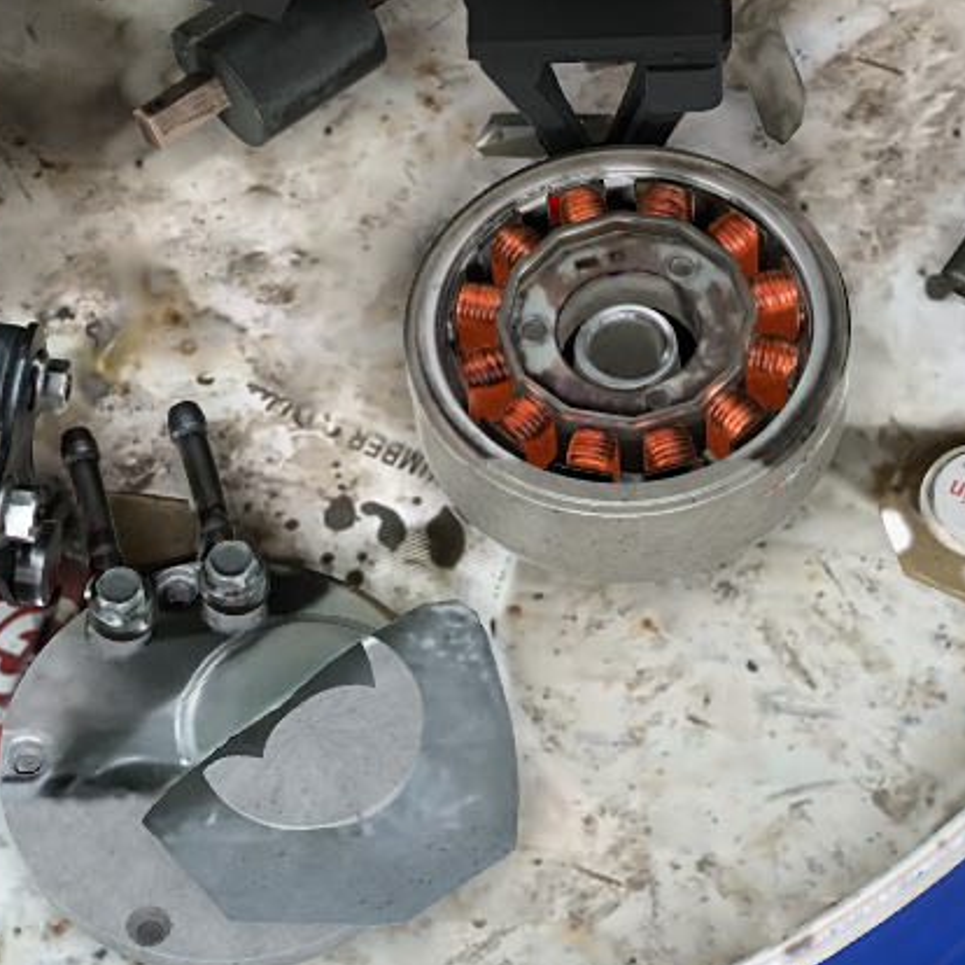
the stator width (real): 0.4 ft.
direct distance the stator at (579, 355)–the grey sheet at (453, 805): 0.4 ft.
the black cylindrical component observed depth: 5.1 ft.
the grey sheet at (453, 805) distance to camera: 4.7 ft.
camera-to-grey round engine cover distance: 4.8 ft.
